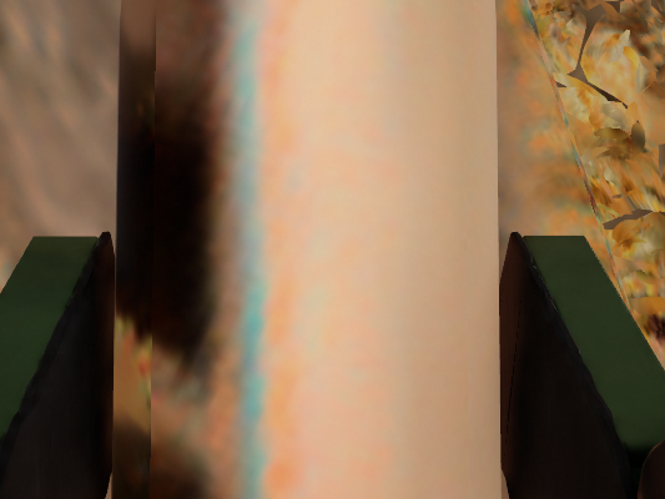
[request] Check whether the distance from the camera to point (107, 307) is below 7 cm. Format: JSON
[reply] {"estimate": false}
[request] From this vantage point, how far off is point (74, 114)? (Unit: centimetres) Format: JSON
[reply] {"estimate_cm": 17.9}
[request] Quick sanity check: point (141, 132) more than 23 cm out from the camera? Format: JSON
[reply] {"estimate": false}
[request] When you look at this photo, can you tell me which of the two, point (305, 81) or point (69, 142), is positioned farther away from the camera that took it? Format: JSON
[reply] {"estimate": "point (69, 142)"}
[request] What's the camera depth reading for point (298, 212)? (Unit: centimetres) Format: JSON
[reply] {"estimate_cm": 8.8}
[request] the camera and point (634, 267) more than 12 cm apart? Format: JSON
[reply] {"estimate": true}
